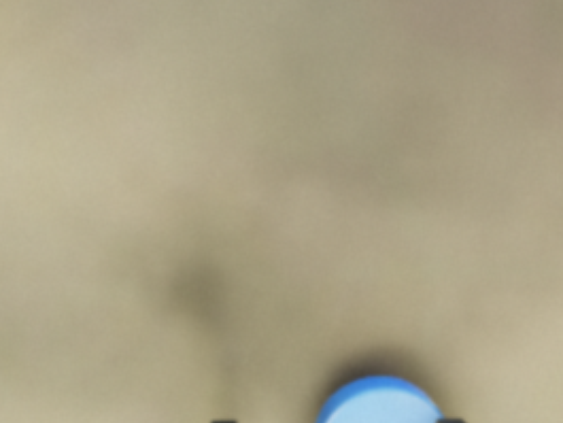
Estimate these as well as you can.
In this image, the depth of pixel column 177, row 336 is roughly 16.8 cm.
The distance between the camera and pixel column 440, row 164 comes out to 16.9 cm.
Along the camera's viewing axis, pixel column 419, row 47 is 16.6 cm out.
Seen from the camera, pixel column 462, row 268 lies at a depth of 17.2 cm.
Pixel column 470, row 409 appears at a camera distance of 17.6 cm.
Pixel column 73, row 168 lies at roughly 16.2 cm from the camera.
